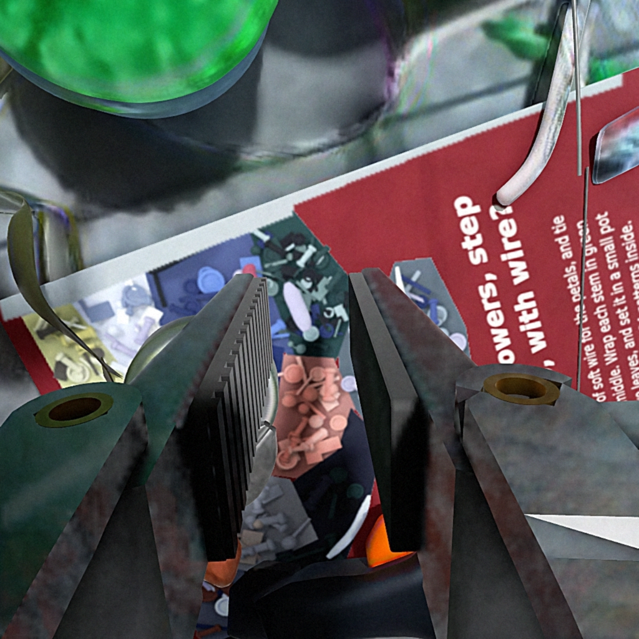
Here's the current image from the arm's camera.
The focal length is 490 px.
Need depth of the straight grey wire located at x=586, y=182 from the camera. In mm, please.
169 millimeters
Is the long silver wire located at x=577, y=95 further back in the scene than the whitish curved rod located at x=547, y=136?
no
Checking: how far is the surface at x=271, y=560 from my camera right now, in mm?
197 millimeters
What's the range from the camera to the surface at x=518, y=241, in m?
0.173 meters
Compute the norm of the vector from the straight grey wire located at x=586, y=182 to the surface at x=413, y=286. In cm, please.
6.9 centimeters
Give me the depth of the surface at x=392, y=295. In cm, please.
8.7 centimeters
